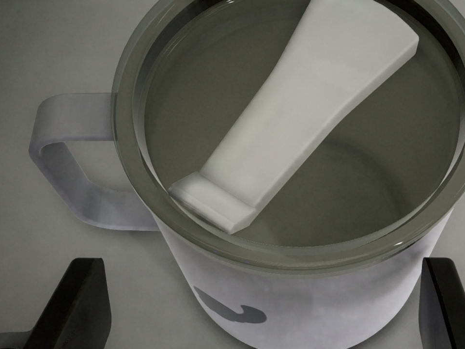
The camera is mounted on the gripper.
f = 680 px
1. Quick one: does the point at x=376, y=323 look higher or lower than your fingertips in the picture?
lower
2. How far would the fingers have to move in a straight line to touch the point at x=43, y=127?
6.8 centimeters
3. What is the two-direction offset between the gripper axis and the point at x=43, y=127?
5.7 centimeters to the left / 3.7 centimeters up
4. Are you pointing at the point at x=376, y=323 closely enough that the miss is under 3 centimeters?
nope
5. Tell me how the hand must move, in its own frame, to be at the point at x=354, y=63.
2.3 centimeters to the right / 5.4 centimeters up / 0.8 centimeters forward
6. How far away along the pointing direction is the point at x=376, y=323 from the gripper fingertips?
2.0 centimeters
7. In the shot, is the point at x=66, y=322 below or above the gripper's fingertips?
below
